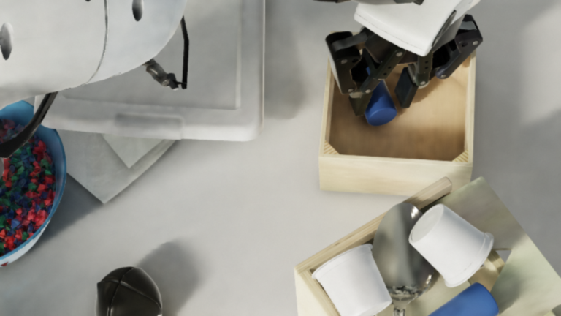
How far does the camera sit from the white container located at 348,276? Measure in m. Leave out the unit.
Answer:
0.924
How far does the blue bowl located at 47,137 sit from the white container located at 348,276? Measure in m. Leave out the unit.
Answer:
0.344
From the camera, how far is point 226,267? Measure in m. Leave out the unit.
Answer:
1.119
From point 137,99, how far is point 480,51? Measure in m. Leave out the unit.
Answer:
0.329
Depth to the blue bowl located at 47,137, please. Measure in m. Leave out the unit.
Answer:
1.132
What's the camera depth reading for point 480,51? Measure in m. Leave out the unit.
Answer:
1.215
